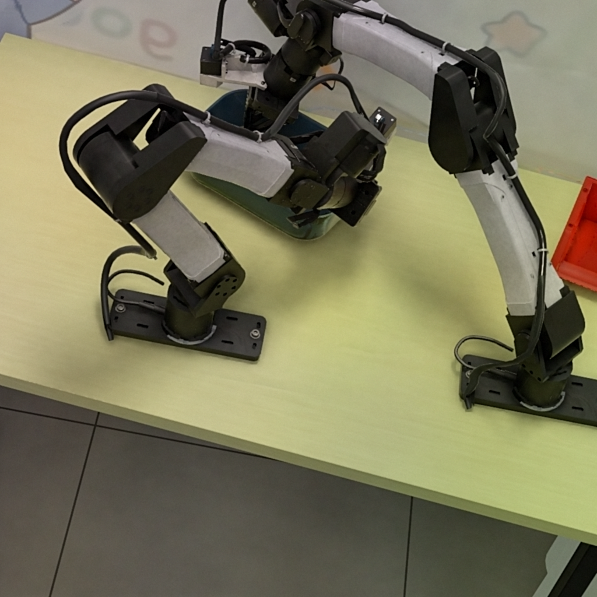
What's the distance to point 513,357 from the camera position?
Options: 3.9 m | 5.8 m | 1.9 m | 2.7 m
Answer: 1.9 m
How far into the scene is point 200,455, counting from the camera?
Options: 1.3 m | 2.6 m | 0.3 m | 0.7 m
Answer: 2.6 m
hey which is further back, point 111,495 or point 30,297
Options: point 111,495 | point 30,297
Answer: point 111,495
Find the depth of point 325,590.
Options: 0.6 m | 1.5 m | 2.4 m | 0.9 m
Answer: 2.4 m
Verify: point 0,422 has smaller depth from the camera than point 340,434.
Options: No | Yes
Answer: No
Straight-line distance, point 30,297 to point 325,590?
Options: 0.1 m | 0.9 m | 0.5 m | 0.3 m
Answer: 0.9 m
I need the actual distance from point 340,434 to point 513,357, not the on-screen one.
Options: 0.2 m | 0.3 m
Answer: 0.3 m
